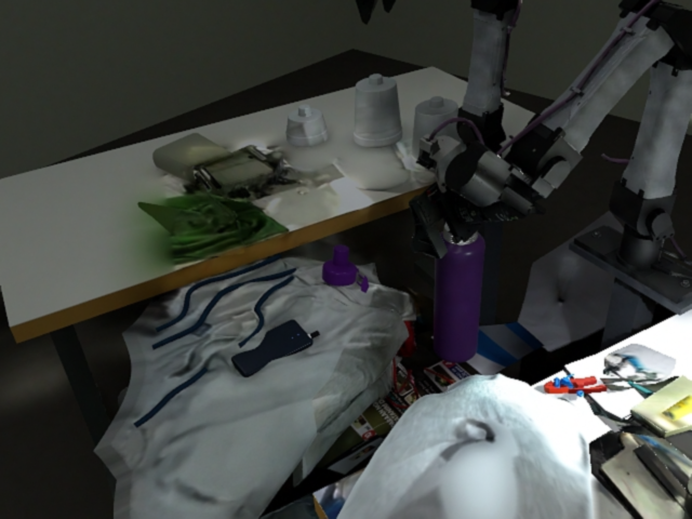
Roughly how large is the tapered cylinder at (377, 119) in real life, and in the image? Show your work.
Real size ≈ 17.3 cm
Edges: (377, 73), (377, 148)
Size in pixels = 148 - 73 = 75 px
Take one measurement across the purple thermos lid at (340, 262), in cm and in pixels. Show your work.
Real size ≈ 7.9 cm
Edges: (340, 245), (340, 286)
Size in pixels = 286 - 245 = 41 px
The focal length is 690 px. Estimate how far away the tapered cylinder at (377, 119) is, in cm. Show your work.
Depth = focal length · real size / size in pixels = 690 · 17.3 / 75 = 159.2 cm
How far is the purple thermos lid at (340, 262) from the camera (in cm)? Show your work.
Depth = focal length · real size / size in pixels = 690 · 7.9 / 41 = 133.0 cm
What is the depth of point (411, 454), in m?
0.833
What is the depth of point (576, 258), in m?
1.676
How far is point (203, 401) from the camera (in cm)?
110.9
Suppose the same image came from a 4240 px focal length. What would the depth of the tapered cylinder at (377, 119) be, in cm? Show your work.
Depth = focal length · real size / size in pixels = 4240 · 17.3 / 75 = 978.0 cm
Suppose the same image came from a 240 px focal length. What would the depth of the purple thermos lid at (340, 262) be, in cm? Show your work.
Depth = focal length · real size / size in pixels = 240 · 7.9 / 41 = 46.2 cm
